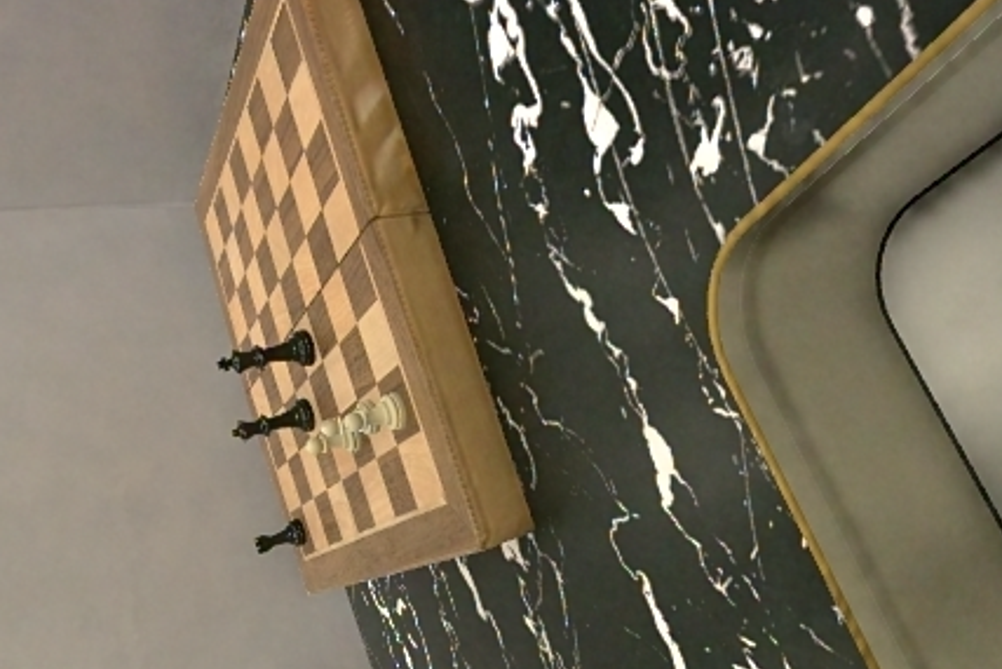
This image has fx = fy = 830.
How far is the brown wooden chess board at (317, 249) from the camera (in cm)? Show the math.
Real size ≈ 28.3 cm
Endpoints: (245, 33), (423, 565)
Apparent size = sqrt((423 - 245)^2 + (565 - 33)^2) = 561 px
Depth = focal length * real size / apparent size = 830 * 28.3 / 561 = 41.9 cm
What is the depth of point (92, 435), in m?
0.562
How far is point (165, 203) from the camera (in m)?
0.650
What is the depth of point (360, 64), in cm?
36.3
